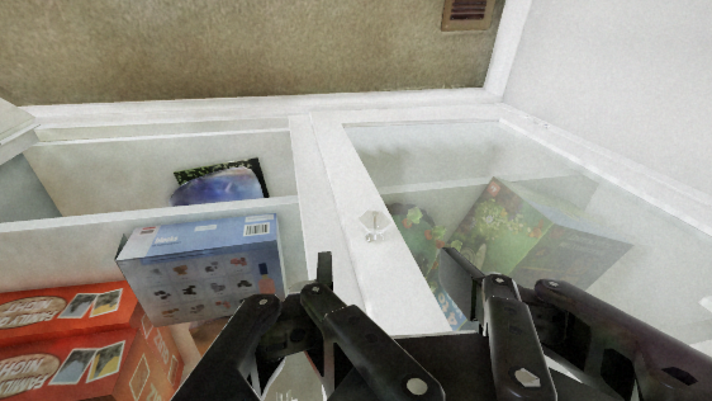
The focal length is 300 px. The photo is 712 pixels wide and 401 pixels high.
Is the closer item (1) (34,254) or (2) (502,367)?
(2) (502,367)

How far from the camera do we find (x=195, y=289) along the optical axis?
1.325 ft

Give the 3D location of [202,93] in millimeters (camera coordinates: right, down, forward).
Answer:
(-366, -253, 680)

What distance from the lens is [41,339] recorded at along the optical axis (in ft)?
1.216

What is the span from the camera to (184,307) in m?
0.418

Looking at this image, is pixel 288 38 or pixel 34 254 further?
pixel 288 38

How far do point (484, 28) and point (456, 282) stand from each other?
81.2 cm

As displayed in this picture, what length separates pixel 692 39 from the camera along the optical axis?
42.9cm

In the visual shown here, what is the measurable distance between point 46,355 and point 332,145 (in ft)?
1.555

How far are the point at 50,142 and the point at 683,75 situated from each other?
1098 millimetres

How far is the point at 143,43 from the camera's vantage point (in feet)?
1.971

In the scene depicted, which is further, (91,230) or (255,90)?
(255,90)

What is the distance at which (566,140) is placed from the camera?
1.962 ft

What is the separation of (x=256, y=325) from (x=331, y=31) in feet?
2.362

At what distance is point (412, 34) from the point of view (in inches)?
28.27

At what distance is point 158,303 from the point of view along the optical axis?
1.320 feet

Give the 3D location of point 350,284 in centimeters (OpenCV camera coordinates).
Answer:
(-0.6, 7.8, 28.0)
